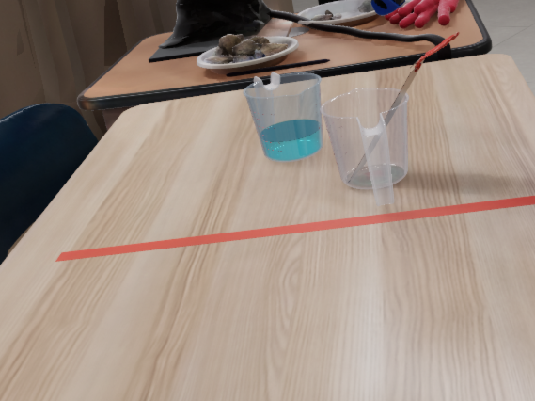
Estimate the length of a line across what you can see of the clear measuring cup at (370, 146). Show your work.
Real size ≈ 8.0 cm
Opposite edges: (332, 146), (408, 147)
Apparent size = √((408 − 332)² + (147 − 146)²) = 76 px
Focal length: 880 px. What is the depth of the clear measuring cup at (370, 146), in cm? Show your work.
Depth = focal length × real size ÷ apparent size = 880 × 8.0 ÷ 76 = 92.6 cm
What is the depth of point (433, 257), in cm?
77.6
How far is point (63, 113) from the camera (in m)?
1.277
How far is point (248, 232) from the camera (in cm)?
89.0
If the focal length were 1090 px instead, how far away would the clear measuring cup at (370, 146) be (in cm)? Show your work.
Depth = focal length × real size ÷ apparent size = 1090 × 8.0 ÷ 76 = 114.7 cm
